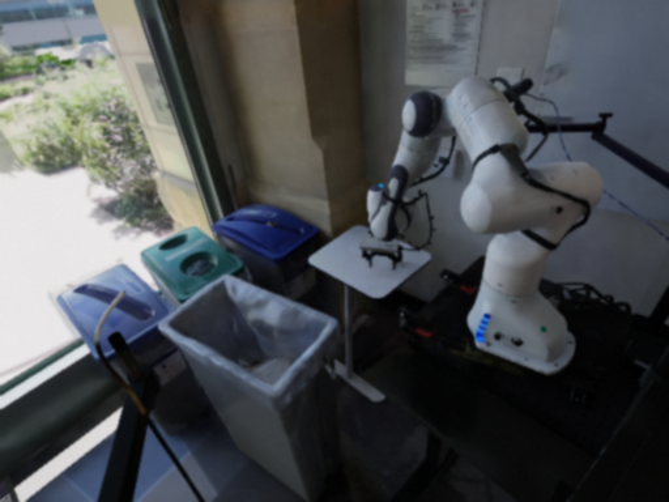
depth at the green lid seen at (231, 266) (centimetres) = 148
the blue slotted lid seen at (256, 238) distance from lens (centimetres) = 164
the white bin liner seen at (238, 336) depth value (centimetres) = 127
